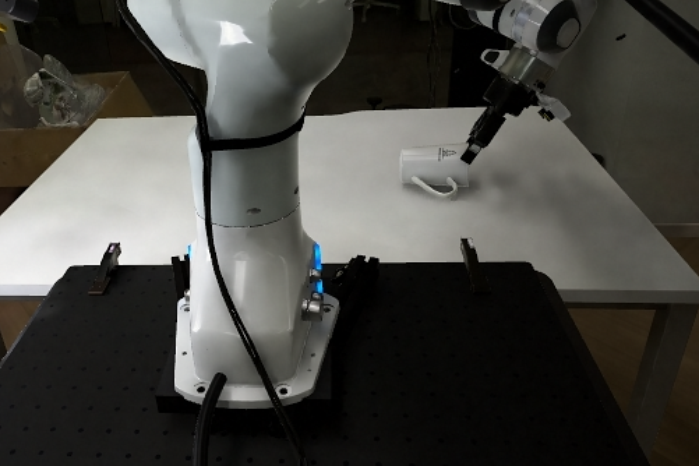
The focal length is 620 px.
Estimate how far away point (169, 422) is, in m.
0.638
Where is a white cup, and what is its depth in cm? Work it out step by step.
Pixel: (433, 163)
Edge pixels: (399, 170), (468, 170)
Apparent size = 468 - 399 = 69 px
Real size ≈ 12.8 cm
Distance from the camera = focal length * real size / apparent size = 620 * 12.8 / 69 = 115.0 cm
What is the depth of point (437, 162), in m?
1.175
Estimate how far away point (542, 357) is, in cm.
67.6
